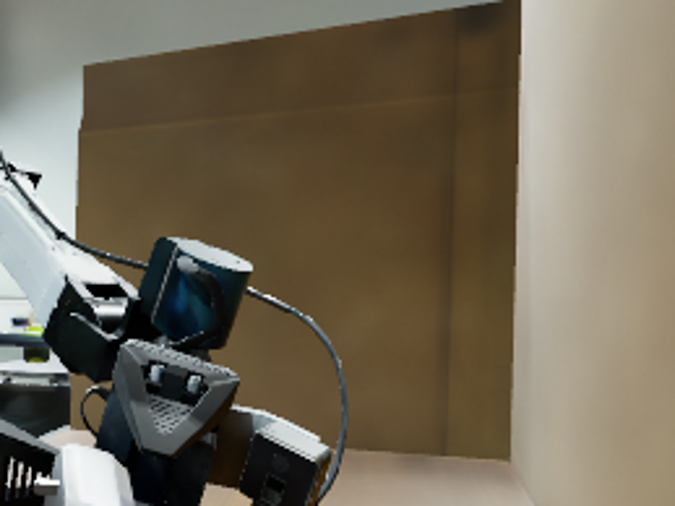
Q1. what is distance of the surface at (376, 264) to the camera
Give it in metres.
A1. Roughly 1.24 m

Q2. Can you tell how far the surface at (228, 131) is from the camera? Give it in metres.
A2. Roughly 1.28 m

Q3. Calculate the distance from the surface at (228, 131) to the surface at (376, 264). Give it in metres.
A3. Roughly 0.37 m

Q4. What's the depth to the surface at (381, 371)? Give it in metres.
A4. Roughly 1.22 m

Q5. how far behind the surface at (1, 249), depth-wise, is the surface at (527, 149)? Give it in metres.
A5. Roughly 0.59 m

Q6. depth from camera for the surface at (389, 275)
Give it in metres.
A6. Roughly 1.24 m

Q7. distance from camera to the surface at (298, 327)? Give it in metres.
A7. Roughly 1.24 m

